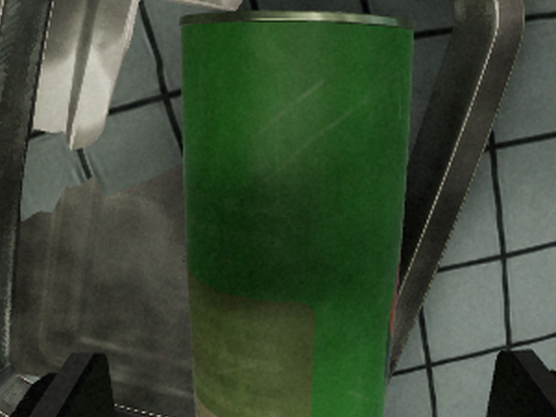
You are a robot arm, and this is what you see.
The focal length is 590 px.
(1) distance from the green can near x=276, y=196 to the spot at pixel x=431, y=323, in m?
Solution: Approximately 0.126 m
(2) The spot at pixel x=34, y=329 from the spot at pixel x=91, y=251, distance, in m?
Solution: Approximately 0.050 m
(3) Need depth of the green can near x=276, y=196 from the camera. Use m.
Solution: Approximately 0.145 m
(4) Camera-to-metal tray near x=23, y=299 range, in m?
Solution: Approximately 0.234 m
